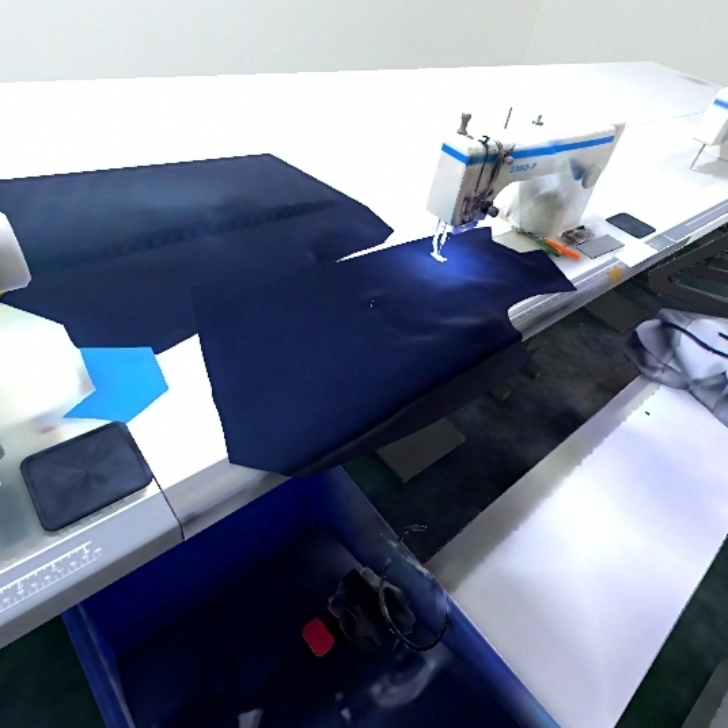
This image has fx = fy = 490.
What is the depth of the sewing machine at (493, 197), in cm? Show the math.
True span ≈ 25.3 cm
Edges: (487, 118), (497, 242)
Span in pixels = sqrt((497 - 487)^2 + (242 - 118)^2) = 124 px
Distance from the camera = focal length * true span / span in pixels = 490 * 25.3 / 124 = 100.0 cm
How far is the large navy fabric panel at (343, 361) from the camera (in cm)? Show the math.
True span ≈ 46.8 cm
Edges: (211, 389), (513, 326)
Span in pixels = sqrt((513 - 211)^2 + (389 - 326)^2) = 309 px
Distance from the camera = focal length * true span / span in pixels = 490 * 46.8 / 309 = 74.2 cm
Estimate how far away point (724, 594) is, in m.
1.287
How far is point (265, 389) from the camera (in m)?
0.623
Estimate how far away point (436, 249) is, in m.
0.926
